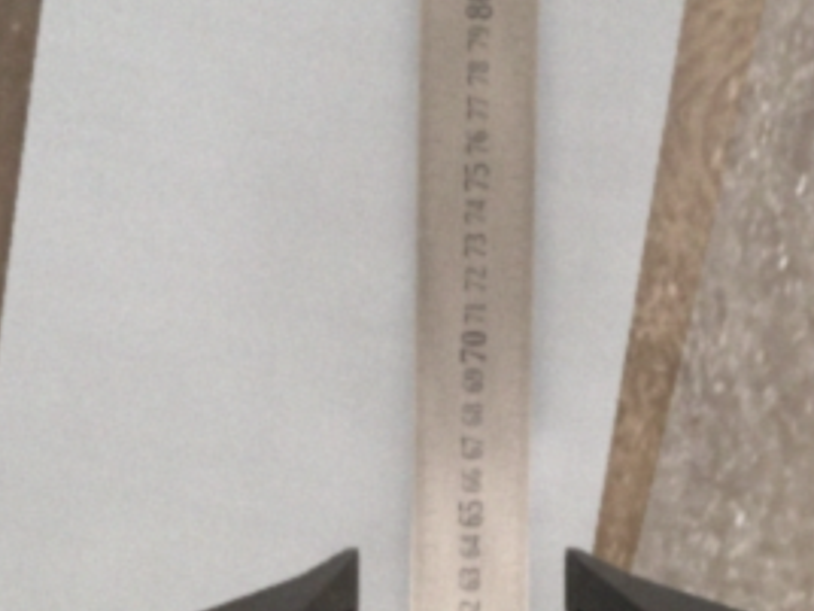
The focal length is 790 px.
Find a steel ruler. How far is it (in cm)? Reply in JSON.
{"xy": [463, 594], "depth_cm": 23.7}
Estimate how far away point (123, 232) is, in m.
0.234
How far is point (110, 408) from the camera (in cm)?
23.7
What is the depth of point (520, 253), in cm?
23.2
